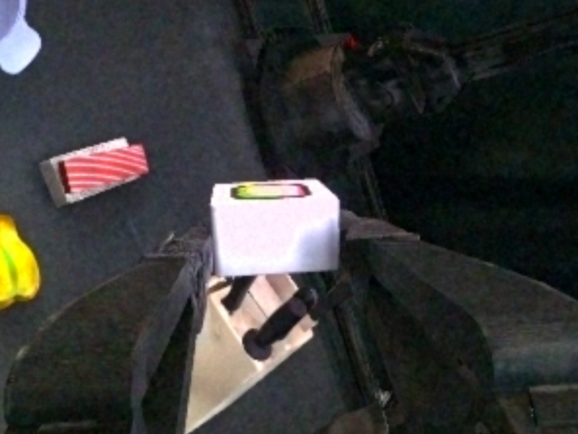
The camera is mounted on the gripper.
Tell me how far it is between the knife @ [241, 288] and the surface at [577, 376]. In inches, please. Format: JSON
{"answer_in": 10.5}
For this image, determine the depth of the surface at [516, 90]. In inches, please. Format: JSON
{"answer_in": 25.7}
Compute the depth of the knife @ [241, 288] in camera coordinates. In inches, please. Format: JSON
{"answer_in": 13.0}
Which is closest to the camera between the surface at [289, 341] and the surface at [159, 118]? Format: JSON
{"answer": "surface at [289, 341]"}
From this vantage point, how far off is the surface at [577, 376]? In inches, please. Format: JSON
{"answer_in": 3.0}
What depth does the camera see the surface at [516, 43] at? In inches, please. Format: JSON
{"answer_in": 18.2}
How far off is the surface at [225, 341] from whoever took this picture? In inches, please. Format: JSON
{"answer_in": 13.5}
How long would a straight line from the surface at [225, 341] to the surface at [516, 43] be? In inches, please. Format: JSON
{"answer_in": 15.0}
